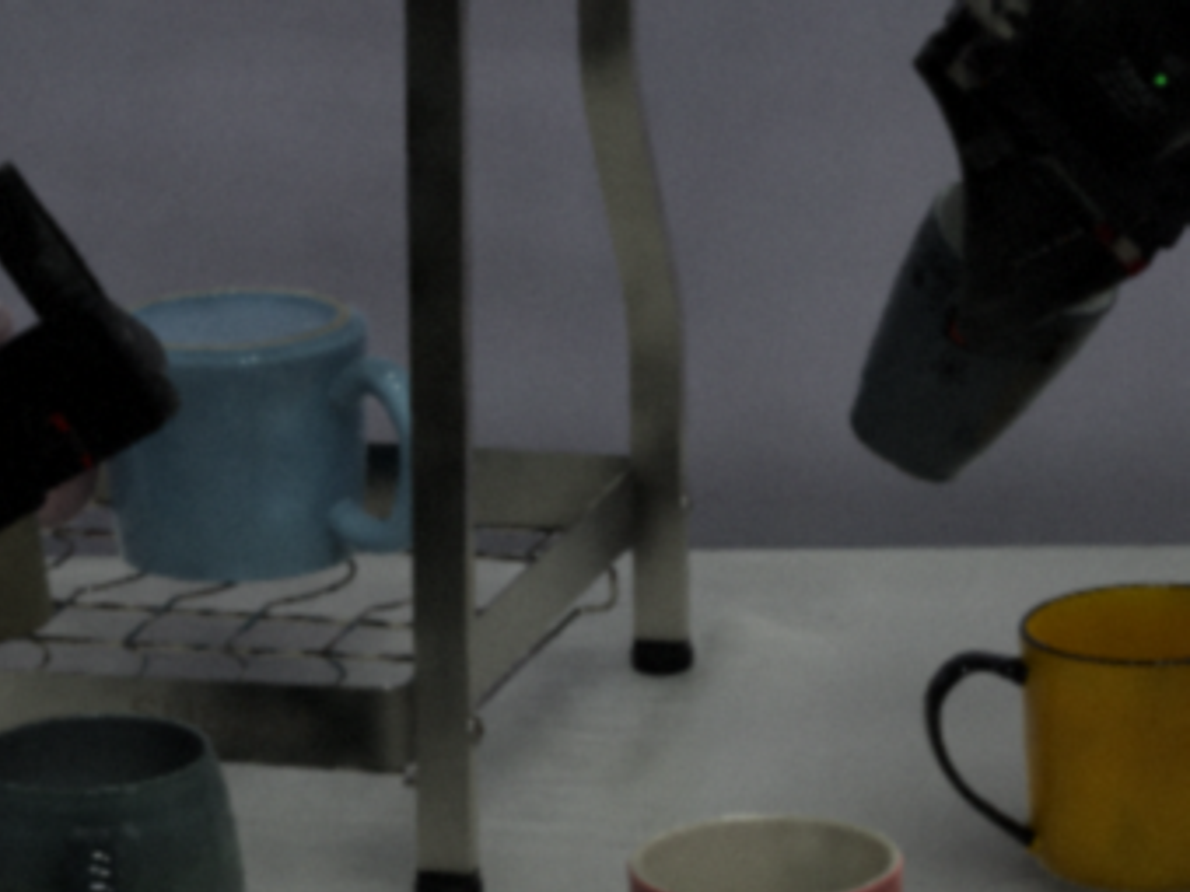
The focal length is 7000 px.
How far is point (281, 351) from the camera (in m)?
2.573
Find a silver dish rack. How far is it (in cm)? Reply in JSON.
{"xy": [334, 718], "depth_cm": 239.8}
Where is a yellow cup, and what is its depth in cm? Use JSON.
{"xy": [1104, 827], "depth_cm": 236.5}
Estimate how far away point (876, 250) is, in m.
2.774
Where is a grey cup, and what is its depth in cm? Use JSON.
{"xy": [908, 400], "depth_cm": 236.8}
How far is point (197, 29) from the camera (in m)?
2.786
